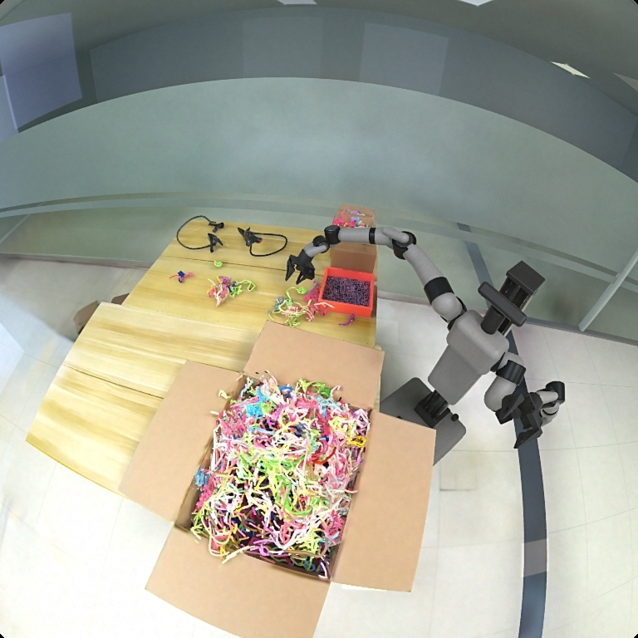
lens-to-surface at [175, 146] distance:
1.7 metres
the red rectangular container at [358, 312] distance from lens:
1.3 metres
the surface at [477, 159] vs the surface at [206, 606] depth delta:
1.1 metres
